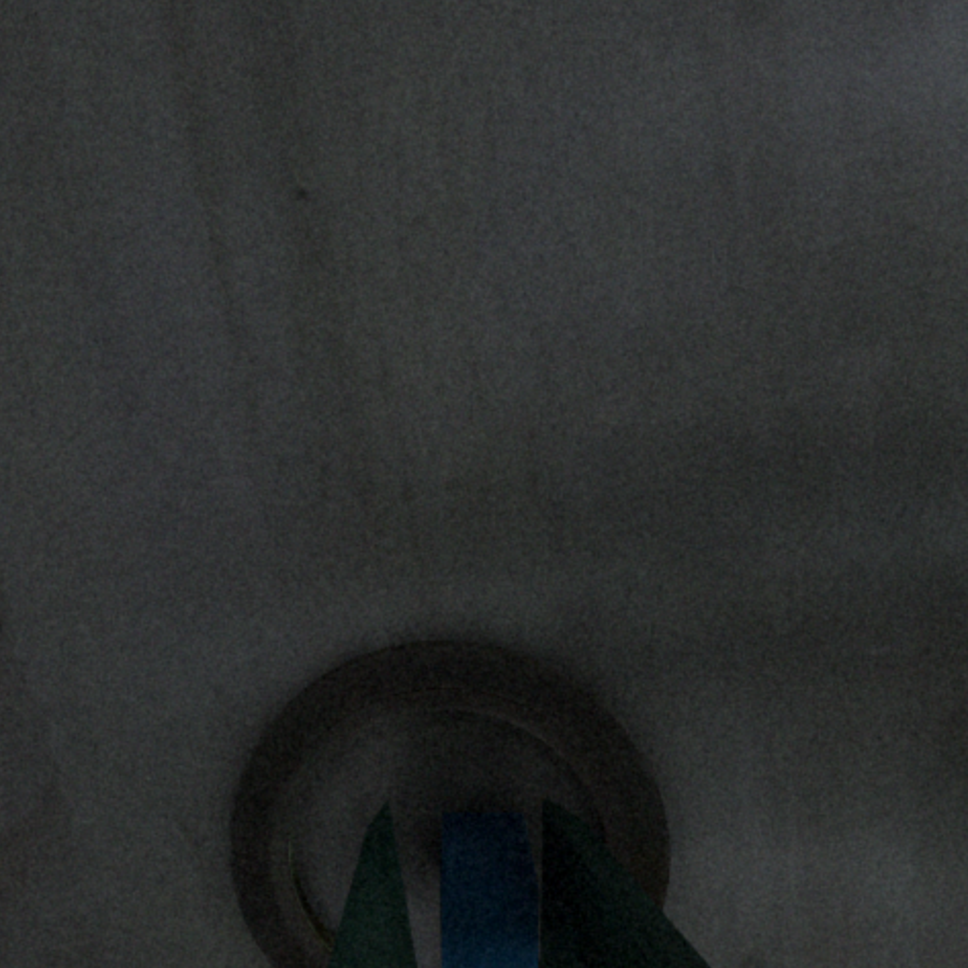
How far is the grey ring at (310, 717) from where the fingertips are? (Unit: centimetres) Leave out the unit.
4.9

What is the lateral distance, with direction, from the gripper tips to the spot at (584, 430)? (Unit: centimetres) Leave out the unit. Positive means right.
+2.6

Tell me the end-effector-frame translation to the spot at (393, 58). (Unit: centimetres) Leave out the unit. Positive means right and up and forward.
[-1.4, +17.2, +1.0]

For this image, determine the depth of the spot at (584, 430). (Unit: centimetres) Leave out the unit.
9.7

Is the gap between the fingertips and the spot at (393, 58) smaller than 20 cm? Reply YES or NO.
YES

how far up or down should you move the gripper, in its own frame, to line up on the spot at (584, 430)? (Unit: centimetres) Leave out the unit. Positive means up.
+9.9

